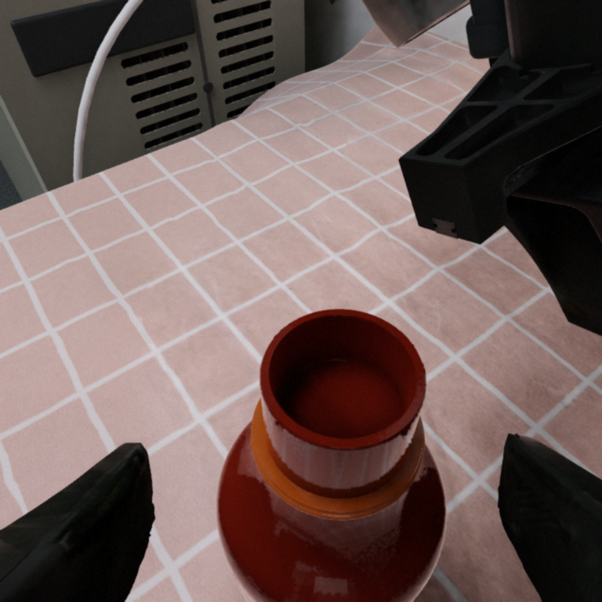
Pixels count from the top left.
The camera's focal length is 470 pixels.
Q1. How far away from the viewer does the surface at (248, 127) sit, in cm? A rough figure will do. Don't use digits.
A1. thirty-nine centimetres

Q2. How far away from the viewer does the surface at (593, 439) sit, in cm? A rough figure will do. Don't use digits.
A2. twenty-one centimetres

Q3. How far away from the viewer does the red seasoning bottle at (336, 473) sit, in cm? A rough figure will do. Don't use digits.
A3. seven centimetres

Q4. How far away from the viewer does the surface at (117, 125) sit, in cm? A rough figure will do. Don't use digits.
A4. forty-eight centimetres

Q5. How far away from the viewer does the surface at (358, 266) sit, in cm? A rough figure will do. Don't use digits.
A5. twenty-eight centimetres

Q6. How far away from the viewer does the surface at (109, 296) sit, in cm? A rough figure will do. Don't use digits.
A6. twenty-seven centimetres

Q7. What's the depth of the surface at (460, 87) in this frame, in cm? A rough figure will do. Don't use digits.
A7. forty-four centimetres

